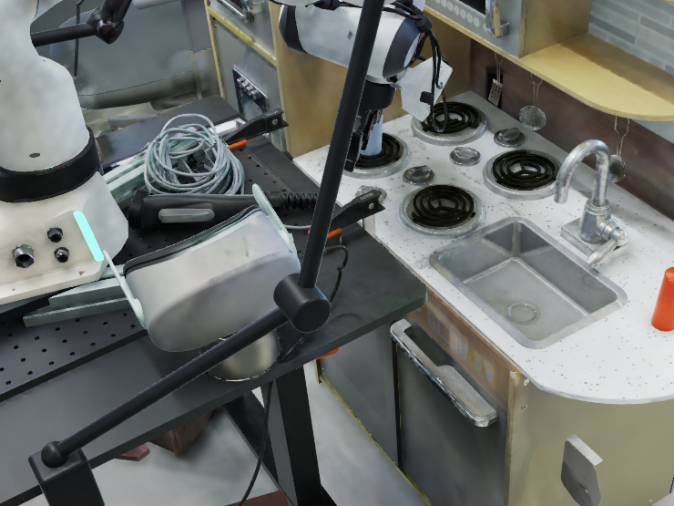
(1) What depth would a depth sensor at the camera report for the sink seen at (541, 310)?
A: 143 centimeters
B: 303 centimeters
Solution: A: 143 centimeters
(2) How far is the surface at (216, 431) from the sink seen at (541, 310)?
A: 80 centimeters
B: 141 centimeters
C: 45 centimeters
Solution: A: 80 centimeters
(3) depth from camera for the surface at (98, 170)
A: 53 centimeters
B: 78 centimeters
C: 36 centimeters
D: 114 centimeters
Solution: D: 114 centimeters
(4) The surface at (300, 194) closer than the surface at (22, 413)?
A: No
B: Yes
Solution: A: No
(5) Depth estimate for the surface at (504, 490), please.
A: 92 centimeters
B: 141 centimeters
Solution: B: 141 centimeters
(6) Tell me the distance between the camera and the surface at (461, 370).
A: 210 centimeters
B: 141 centimeters
Solution: B: 141 centimeters
(7) If I'm looking through this camera, how far away is the surface at (646, 24)?
A: 132 centimeters
B: 73 centimeters
C: 241 centimeters
Solution: A: 132 centimeters
(8) please estimate depth for the surface at (216, 431)
A: 293 centimeters
B: 194 centimeters
Solution: B: 194 centimeters
